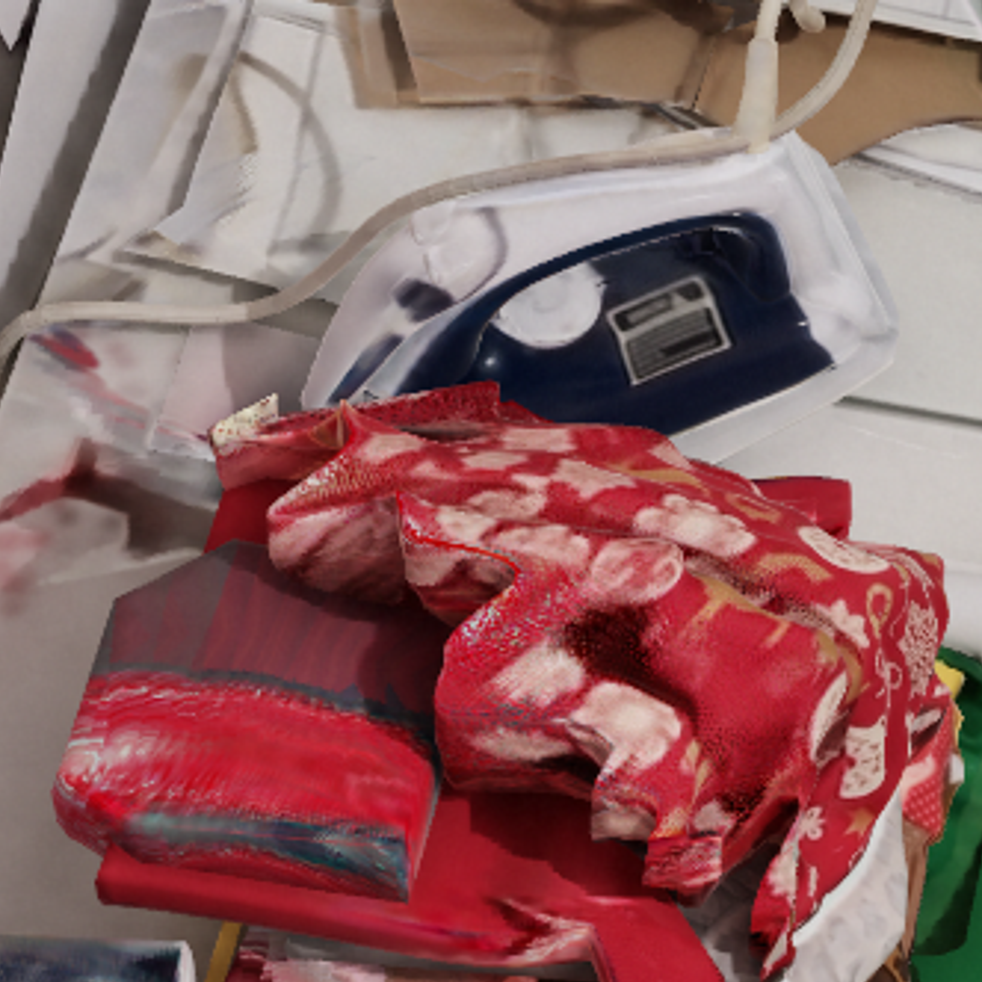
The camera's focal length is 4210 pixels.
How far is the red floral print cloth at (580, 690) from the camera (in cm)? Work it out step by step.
True size ≈ 26.1 cm
Endpoints: (150, 582), (902, 771)
Size in the image = √((902 - 150)² + (771 - 582)²) = 775 px
Distance = focal length · true size / size in the image = 4210 · 26.1 / 775 = 141.8 cm
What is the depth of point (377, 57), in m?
1.731
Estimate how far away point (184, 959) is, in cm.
137.5
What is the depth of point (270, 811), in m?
1.348
